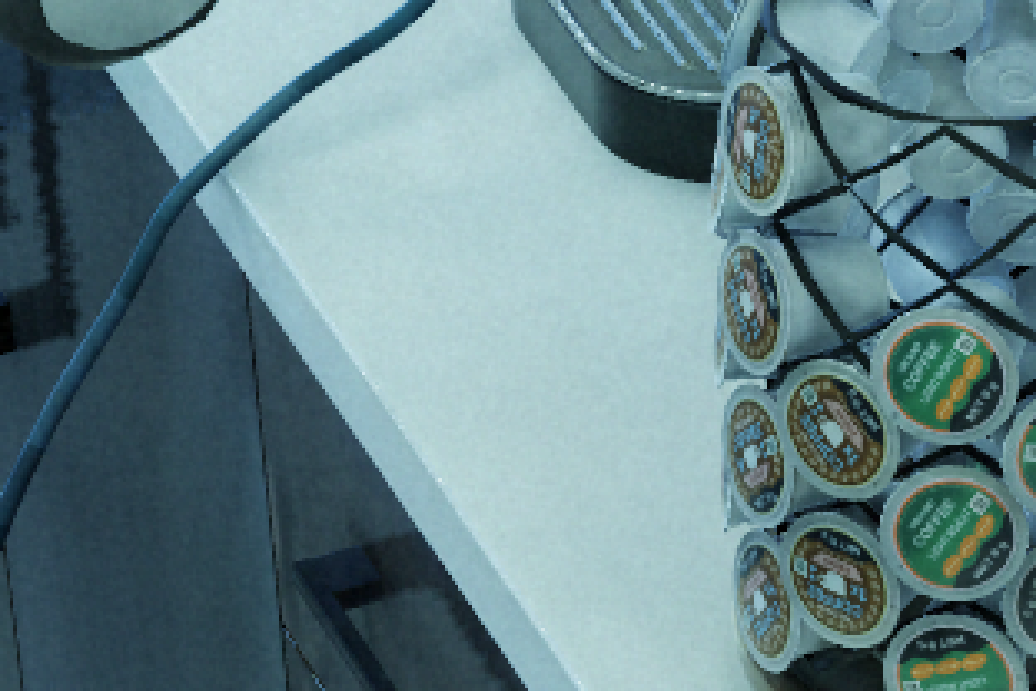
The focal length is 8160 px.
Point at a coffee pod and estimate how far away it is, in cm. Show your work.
Location: (845, 566)
Endpoints: (805, 515), (880, 640)
Span in the image = √((880 − 805)² + (640 − 515)²) = 146 px
Physical span ≈ 5.0 cm
Depth = focal length × physical span / span in the image = 8160 × 5.0 / 146 = 279.5 cm
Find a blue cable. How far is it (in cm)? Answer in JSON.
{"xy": [121, 300], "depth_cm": 317.0}
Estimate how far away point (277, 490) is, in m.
3.254
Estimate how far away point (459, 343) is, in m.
3.066
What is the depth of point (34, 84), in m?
3.465
